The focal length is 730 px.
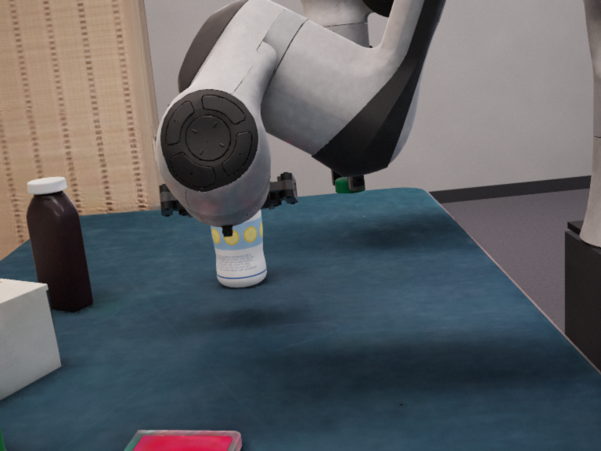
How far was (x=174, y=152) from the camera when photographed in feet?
1.670

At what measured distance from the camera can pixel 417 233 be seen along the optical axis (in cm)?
110.0

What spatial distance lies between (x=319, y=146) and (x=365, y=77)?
0.211 feet

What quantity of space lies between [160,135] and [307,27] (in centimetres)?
14.6

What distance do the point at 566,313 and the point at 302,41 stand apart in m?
0.708

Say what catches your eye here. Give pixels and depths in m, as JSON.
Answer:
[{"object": "dark brown bottle", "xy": [65, 275], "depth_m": 0.874}]

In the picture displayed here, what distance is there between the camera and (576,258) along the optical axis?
1017 millimetres

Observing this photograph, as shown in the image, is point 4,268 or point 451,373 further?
point 4,268

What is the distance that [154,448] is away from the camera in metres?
0.549

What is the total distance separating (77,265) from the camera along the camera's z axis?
2.895 feet

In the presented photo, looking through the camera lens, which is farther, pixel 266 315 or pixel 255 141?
pixel 266 315

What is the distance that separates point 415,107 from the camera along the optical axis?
0.570 m

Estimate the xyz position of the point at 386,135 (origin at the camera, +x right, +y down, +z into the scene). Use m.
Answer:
(0.065, -0.068, 0.551)

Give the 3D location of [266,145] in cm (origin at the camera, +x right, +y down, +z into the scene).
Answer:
(-2.5, -5.9, 53.2)

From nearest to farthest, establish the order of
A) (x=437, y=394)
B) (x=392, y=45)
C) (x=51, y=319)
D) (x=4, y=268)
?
(x=392, y=45) → (x=437, y=394) → (x=51, y=319) → (x=4, y=268)

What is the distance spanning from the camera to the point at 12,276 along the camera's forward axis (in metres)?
1.066

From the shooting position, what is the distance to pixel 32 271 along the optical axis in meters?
1.085

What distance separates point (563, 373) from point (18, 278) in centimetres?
76.9
